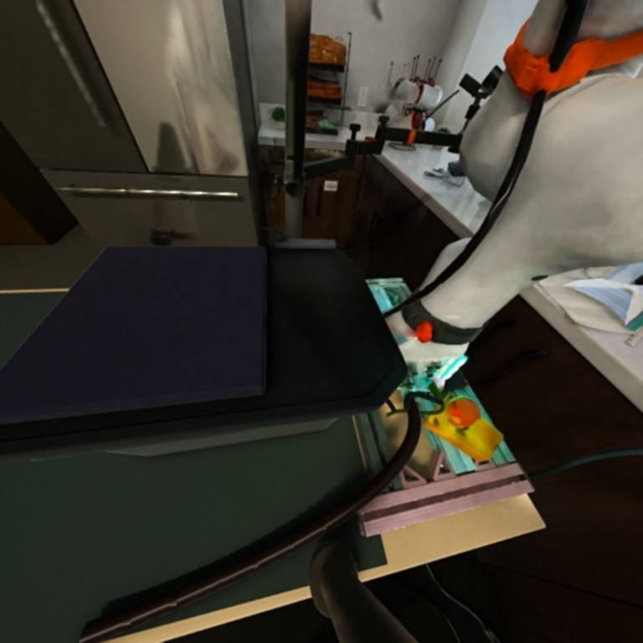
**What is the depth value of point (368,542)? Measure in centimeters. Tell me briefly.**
30.5 cm, roughly.

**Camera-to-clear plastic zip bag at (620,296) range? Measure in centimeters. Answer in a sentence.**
Its depth is about 47.4 cm.

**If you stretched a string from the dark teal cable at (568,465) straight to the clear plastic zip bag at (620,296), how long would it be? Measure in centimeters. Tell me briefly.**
~37.7 cm

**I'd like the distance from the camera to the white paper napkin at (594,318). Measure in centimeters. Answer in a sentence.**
That's 48.4 cm.

